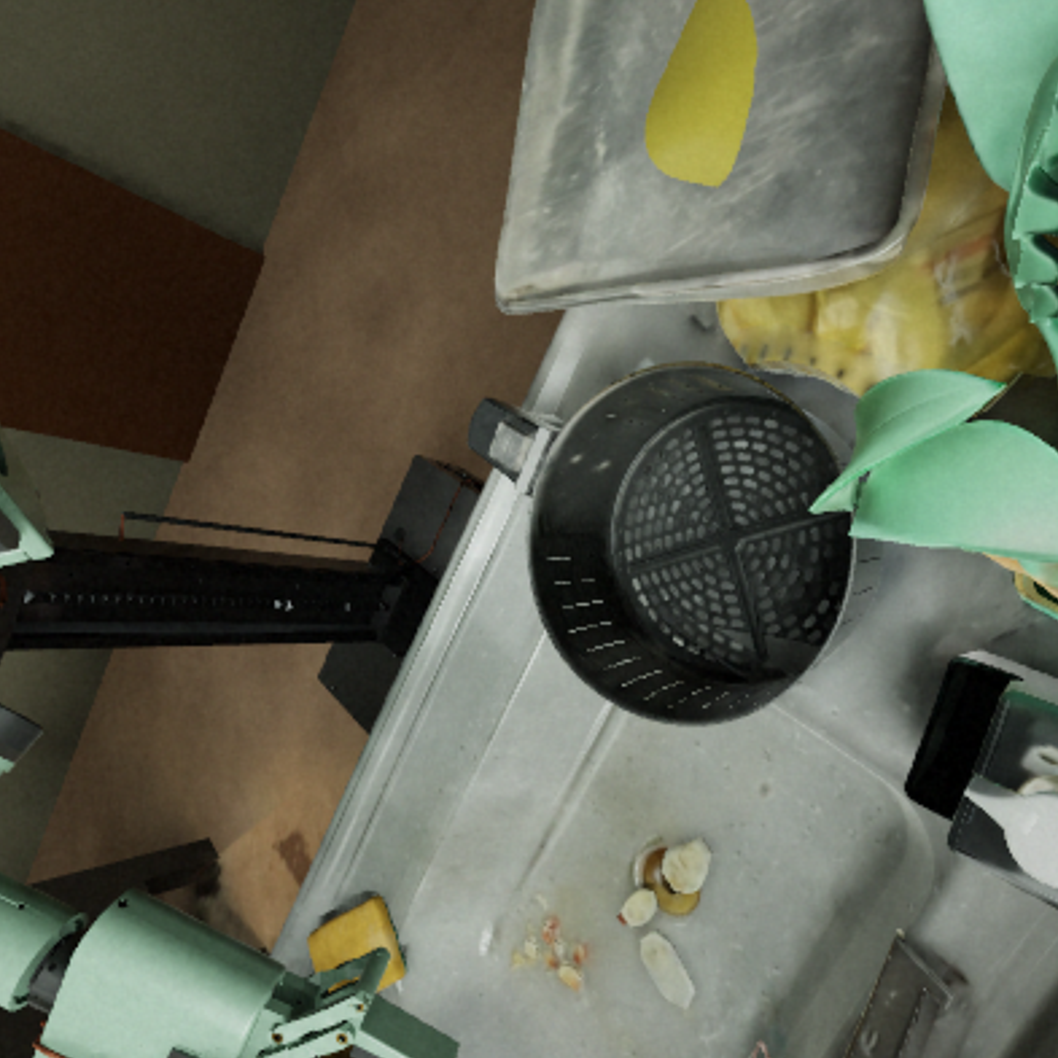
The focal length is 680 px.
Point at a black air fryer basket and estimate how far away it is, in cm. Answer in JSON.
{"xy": [588, 520], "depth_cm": 52.8}
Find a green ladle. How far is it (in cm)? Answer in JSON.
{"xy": [1010, 507], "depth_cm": 14.0}
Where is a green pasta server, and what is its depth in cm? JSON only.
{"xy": [1051, 119], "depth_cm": 16.5}
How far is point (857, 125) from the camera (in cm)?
37.3
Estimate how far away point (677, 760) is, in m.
0.620
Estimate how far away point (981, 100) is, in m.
0.210
